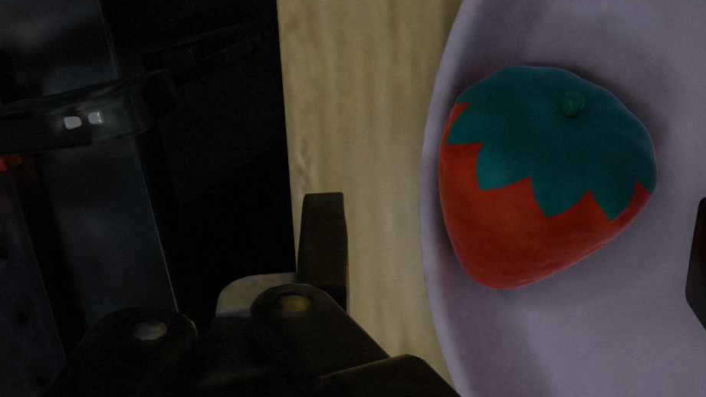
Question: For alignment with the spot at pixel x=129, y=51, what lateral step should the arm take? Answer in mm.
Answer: left by 102

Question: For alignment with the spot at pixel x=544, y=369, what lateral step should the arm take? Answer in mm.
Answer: right by 20

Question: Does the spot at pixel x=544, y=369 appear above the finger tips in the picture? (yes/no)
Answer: no

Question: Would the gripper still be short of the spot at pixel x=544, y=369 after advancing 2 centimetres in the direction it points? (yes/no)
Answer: yes

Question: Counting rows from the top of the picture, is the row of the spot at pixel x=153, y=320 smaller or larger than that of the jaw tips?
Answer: larger

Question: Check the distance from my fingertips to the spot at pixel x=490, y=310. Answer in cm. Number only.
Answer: 6.0

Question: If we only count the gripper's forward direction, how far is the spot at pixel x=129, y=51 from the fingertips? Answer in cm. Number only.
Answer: 13.4

